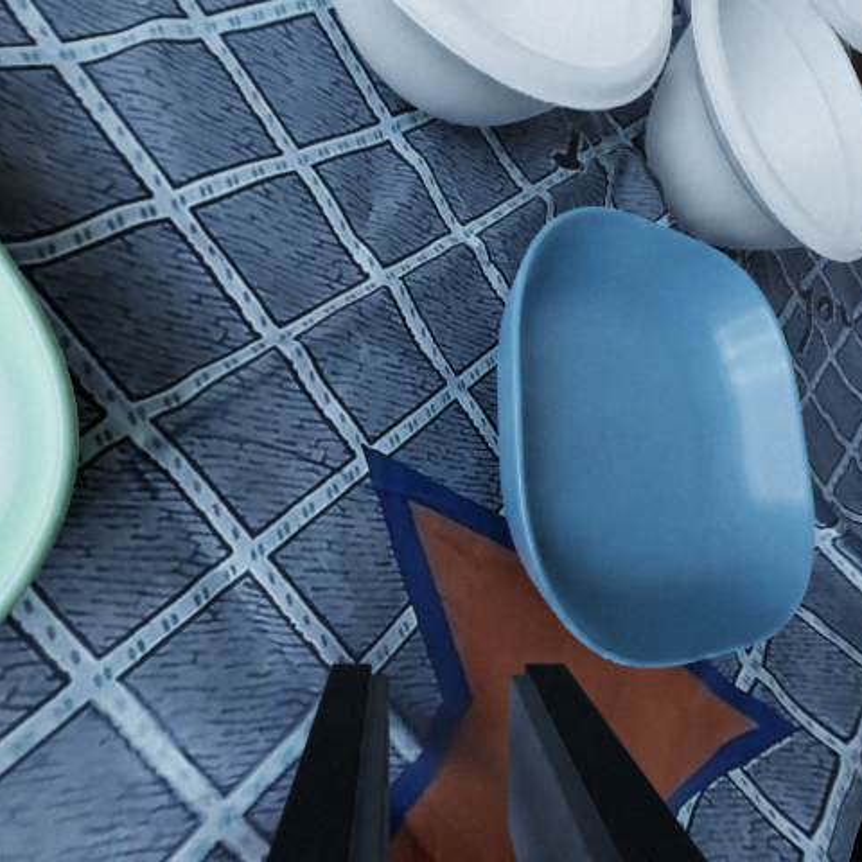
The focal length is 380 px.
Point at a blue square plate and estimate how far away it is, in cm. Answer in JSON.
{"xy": [624, 351], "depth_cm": 15.8}
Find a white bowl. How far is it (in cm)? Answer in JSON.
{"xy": [756, 166], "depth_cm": 13.3}
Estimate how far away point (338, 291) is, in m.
0.117
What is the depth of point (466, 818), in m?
0.107
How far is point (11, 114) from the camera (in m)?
0.090
